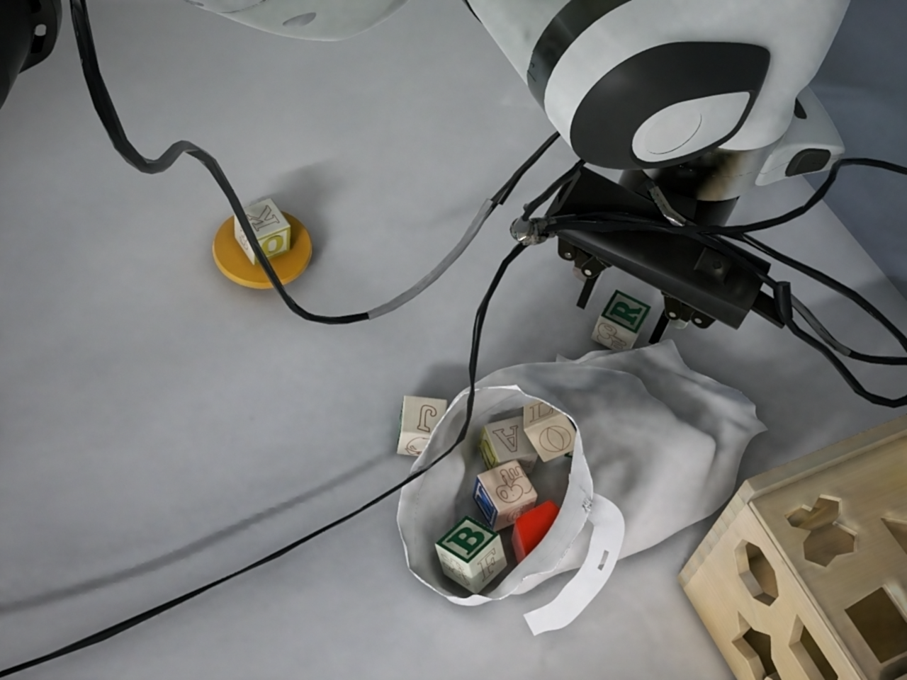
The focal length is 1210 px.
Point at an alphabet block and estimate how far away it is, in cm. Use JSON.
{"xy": [626, 322], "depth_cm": 88.7}
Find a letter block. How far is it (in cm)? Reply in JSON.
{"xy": [472, 540], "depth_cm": 76.6}
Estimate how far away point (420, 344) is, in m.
0.89
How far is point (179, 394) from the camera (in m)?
0.84
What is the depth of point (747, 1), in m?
0.60
